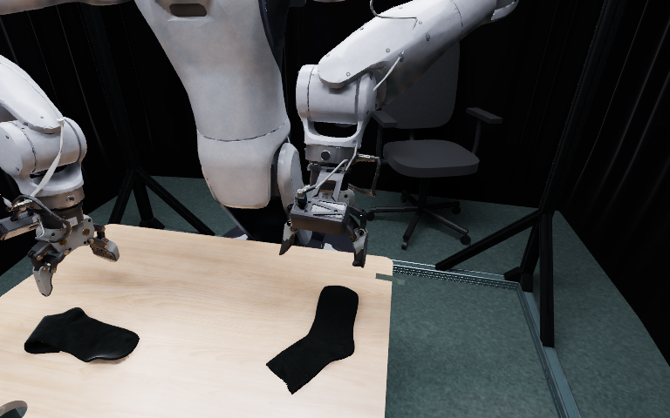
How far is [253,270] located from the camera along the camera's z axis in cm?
83.7

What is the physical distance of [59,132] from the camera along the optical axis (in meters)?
0.541

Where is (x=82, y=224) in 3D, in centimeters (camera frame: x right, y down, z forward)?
(-43.2, 2.6, 61.4)

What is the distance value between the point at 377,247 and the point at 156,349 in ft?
4.976

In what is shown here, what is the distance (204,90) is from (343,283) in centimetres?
51.4

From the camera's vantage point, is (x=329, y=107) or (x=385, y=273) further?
(x=385, y=273)

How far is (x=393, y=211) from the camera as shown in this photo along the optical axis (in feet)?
7.360

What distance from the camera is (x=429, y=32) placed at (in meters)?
0.475

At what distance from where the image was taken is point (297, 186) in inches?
40.43

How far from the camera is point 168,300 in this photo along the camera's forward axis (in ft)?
2.435

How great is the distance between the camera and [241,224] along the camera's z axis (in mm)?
1191

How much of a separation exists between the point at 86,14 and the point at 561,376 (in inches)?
94.04

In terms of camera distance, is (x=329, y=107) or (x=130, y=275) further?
(x=130, y=275)

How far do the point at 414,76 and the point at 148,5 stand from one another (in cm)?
50.0

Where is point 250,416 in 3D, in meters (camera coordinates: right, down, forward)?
(-0.125, 0.309, 0.534)

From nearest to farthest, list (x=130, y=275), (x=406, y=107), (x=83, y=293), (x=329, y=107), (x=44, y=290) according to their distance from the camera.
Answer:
(x=329, y=107) → (x=44, y=290) → (x=83, y=293) → (x=130, y=275) → (x=406, y=107)

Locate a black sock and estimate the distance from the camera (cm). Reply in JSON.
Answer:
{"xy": [66, 325], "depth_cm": 66.0}

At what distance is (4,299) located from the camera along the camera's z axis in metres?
0.735
